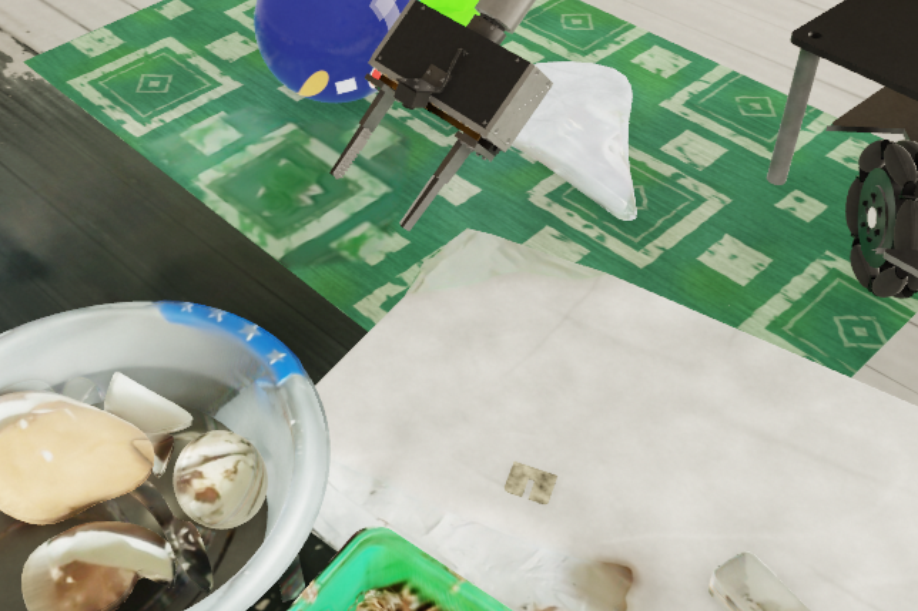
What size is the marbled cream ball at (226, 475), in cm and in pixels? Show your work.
Actual size ≈ 7.9 cm
Opposite edges: (181, 453), (259, 492)
Size in the image = √((259 - 181)² + (492 - 453)²) = 87 px
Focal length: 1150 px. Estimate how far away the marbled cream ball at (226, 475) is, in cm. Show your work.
Distance = focal length · actual size / size in the image = 1150 · 7.9 / 87 = 104.4 cm
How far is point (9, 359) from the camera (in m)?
1.101
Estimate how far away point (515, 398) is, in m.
1.205
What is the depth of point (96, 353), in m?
1.140
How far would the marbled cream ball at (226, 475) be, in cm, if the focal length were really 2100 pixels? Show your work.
Distance = focal length · actual size / size in the image = 2100 · 7.9 / 87 = 190.7 cm
